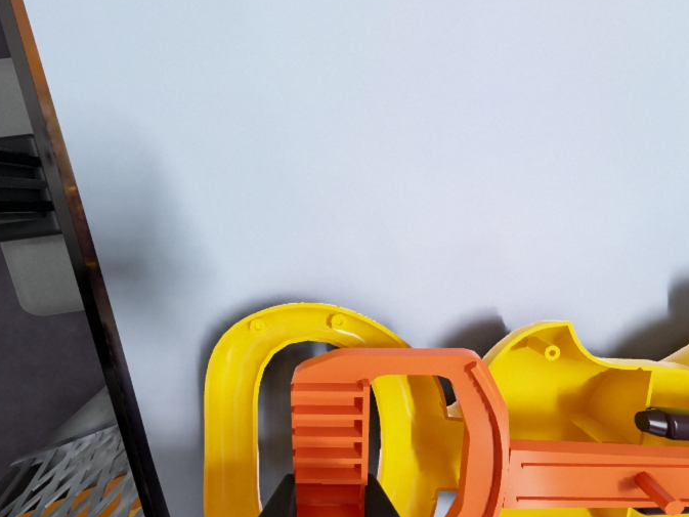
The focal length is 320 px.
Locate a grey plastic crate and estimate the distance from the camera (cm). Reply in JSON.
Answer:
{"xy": [103, 450], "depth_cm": 45.2}

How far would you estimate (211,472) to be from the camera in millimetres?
92

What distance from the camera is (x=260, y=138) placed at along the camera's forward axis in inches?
3.78

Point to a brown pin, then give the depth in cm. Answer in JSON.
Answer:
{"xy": [673, 420], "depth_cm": 9.3}

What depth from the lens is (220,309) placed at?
4.06 inches

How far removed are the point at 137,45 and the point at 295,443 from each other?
11.6 centimetres

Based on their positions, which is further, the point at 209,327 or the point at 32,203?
the point at 32,203

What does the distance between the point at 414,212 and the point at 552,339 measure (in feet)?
0.185

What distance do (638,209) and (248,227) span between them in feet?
0.425

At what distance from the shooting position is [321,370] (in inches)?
3.06

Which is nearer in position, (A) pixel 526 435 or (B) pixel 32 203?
(A) pixel 526 435

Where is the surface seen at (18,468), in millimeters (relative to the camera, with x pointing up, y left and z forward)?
(-348, 541, 509)

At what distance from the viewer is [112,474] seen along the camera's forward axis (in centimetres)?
39.1

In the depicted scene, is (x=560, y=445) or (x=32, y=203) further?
(x=32, y=203)

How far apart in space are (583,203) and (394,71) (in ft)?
0.247

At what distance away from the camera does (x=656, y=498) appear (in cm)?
7.9

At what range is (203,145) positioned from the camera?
0.095 metres

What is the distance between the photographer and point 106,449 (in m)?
0.452

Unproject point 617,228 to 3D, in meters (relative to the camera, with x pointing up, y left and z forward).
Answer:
(0.010, -0.092, 0.114)
